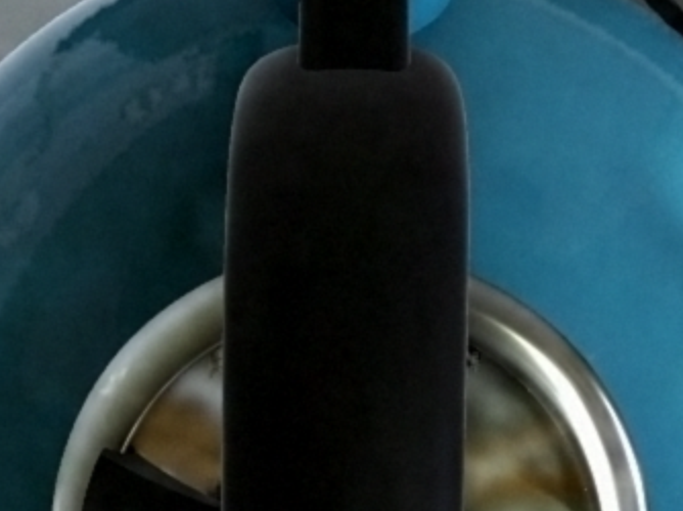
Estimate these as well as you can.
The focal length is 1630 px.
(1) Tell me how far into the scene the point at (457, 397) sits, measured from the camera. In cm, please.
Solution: Looks like 18.6 cm.
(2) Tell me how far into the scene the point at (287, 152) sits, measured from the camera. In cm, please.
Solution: Its depth is about 19.9 cm.
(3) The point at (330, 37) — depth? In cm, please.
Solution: About 21.8 cm from the camera.
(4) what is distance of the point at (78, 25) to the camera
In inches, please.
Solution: 11.3 in, roughly.
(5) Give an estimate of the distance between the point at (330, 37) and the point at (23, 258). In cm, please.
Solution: Just about 7.5 cm.
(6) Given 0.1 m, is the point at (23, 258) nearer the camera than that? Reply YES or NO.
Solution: NO
